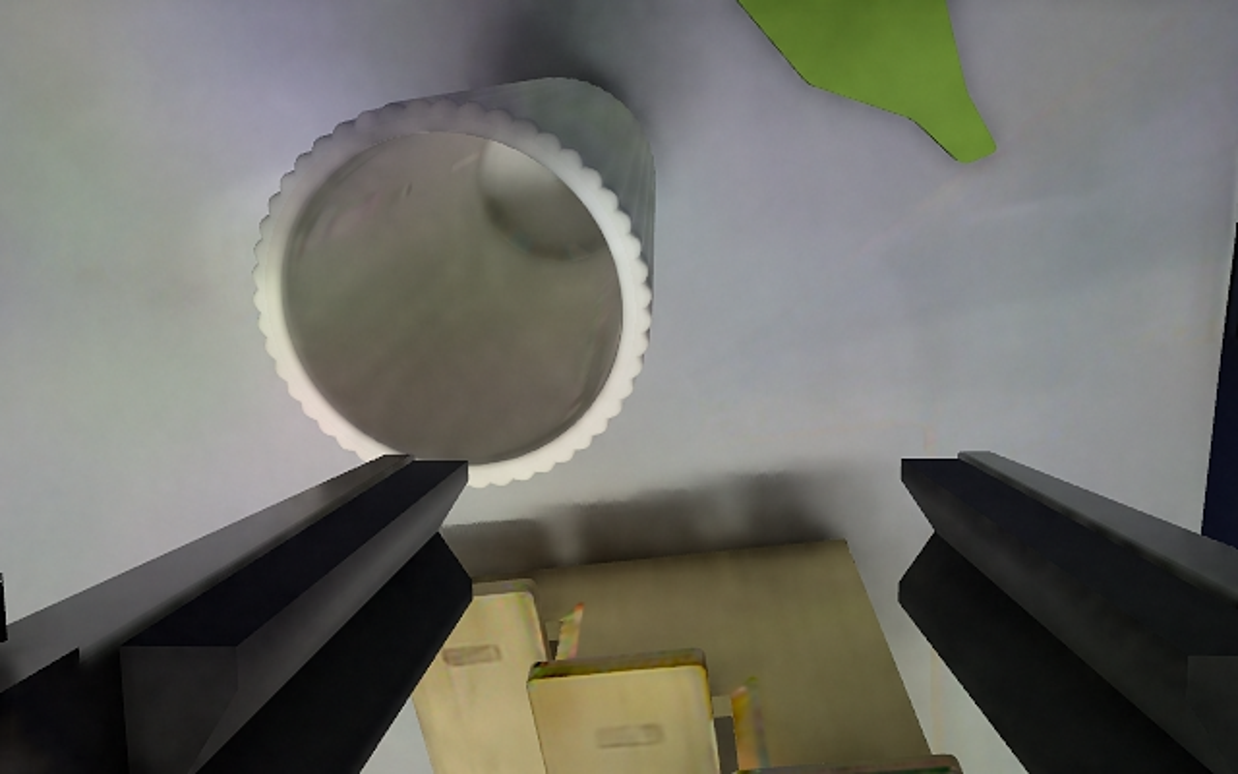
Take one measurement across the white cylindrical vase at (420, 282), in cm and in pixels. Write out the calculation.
Actual span ≈ 7.5 cm
Edge pixels: (255, 282), (653, 282)
Span in the image = 653 - 255 = 398 px
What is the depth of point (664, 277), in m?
0.36
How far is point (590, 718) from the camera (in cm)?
30.8
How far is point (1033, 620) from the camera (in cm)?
8.0
